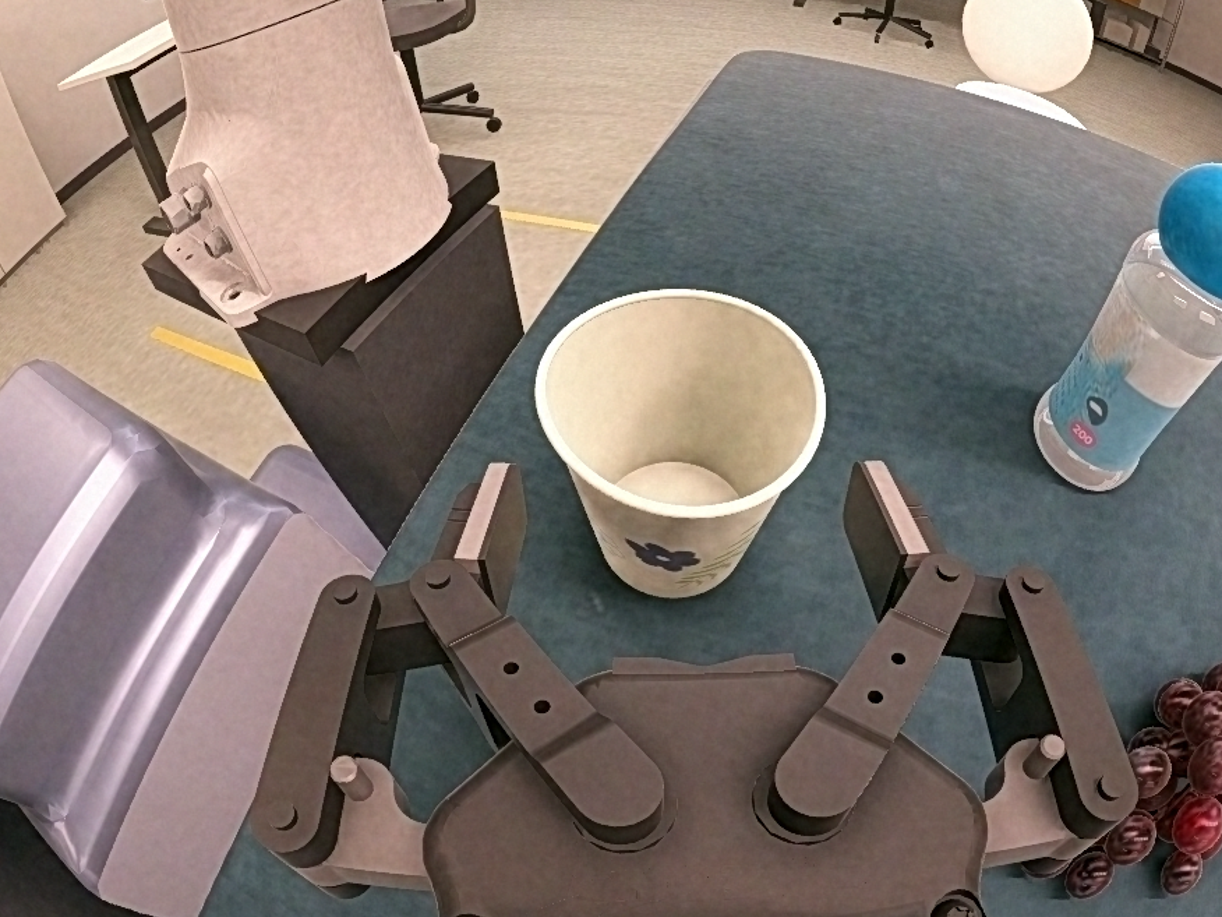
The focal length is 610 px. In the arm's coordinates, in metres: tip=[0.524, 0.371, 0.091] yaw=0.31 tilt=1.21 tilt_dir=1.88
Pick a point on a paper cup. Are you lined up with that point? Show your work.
Paper cup: at (671, 447)
Spot straight below the gripper: (680, 569)
Gap right in the image ≈ -0.002 m
Gap up in the image ≈ 0.046 m
Image right, in the arm's axes = (cos(yaw), sin(yaw)) = (cos(0.31), sin(0.31)) = (0.952, 0.305)
Image up, in the arm's axes = (-sin(yaw), cos(yaw)) = (-0.305, 0.952)
Move = gap right × image right + gap up × image up = -0.002 × (0.952, 0.305) + 0.046 × (-0.305, 0.952) = (-0.016, 0.043) m
New position = tip + move = (0.524, 0.371) + (-0.016, 0.043) = (0.508, 0.414) m
Distance to move = √((-0.016)² + 0.043²) = 0.046 m
Lined up (within 0.02 m)? 0.046 ≥ 0.02, so no
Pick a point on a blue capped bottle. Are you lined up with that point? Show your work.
Blue capped bottle: at (1108, 390)
Spot straight below the gripper: (680, 569)
Gap right in the image ≈ 0.168 m
Gap up in the image ≈ 0.039 m
Image right, in the arm's axes = (cos(yaw), sin(yaw)) = (cos(0.31), sin(0.31)) = (0.952, 0.305)
Image up, in the arm's axes = (-sin(yaw), cos(yaw)) = (-0.305, 0.952)
Move = gap right × image right + gap up × image up = 0.168 × (0.952, 0.305) + 0.039 × (-0.305, 0.952) = (0.148, 0.088) m
New position = tip + move = (0.524, 0.371) + (0.148, 0.088) = (0.672, 0.459) m
Distance to move = √(0.148² + 0.088²) = 0.172 m
Lined up (within 0.02 m)? 0.172 ≥ 0.02, so no
